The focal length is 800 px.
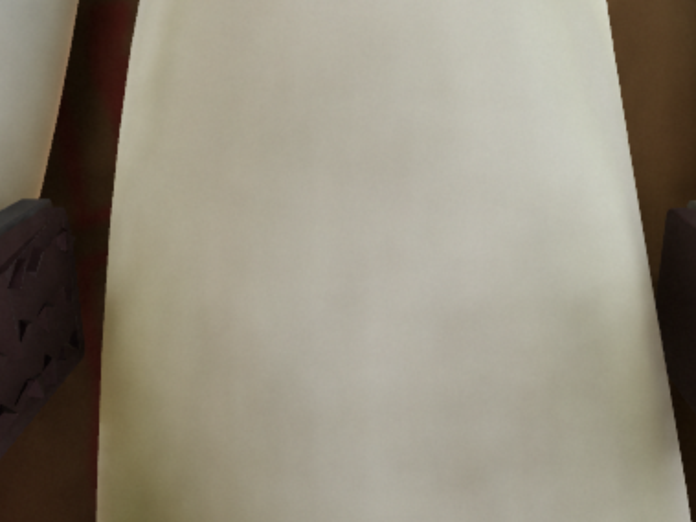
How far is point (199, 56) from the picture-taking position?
0.08m

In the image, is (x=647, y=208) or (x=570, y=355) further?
(x=647, y=208)

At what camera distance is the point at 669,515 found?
0.07 m

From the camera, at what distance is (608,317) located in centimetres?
6.9

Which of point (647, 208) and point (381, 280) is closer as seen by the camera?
point (381, 280)

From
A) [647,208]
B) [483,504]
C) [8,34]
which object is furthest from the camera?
[647,208]

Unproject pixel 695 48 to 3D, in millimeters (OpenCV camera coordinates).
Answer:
(64, -39, 144)

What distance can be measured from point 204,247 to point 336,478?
0.077 ft

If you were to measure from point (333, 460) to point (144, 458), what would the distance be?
0.02 m

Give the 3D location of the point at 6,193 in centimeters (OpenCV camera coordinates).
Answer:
(-4.1, -0.8, 10.0)

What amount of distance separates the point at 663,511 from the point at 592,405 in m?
0.01

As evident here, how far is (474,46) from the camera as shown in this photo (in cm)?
7.3

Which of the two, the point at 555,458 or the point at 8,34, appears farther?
the point at 8,34

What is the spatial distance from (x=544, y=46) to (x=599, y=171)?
13mm

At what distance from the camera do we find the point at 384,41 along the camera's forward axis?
72 millimetres

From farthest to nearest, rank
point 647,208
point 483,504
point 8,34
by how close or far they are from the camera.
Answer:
point 647,208 > point 8,34 > point 483,504

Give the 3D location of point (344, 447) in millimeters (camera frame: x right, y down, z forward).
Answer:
(0, 14, 60)

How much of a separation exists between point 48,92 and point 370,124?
6.0 cm

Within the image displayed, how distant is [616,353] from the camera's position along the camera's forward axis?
0.225 ft

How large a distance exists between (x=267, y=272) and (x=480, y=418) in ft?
0.07

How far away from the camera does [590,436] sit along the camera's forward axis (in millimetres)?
64

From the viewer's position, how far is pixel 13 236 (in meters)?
0.09

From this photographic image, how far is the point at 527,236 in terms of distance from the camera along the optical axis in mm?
67
